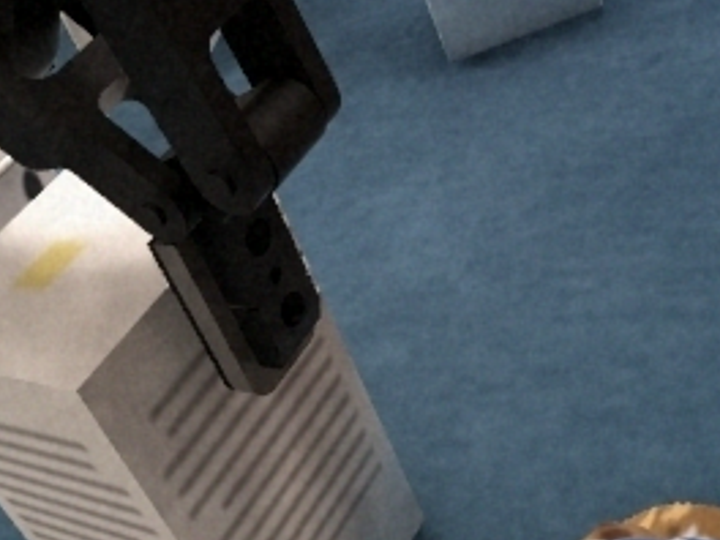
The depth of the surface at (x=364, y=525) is twenty-six centimetres.
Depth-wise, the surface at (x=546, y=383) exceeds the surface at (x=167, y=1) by seventeen centimetres.
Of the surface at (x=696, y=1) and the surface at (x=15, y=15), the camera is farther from the surface at (x=696, y=1).
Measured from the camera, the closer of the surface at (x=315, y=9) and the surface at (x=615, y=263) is the surface at (x=615, y=263).
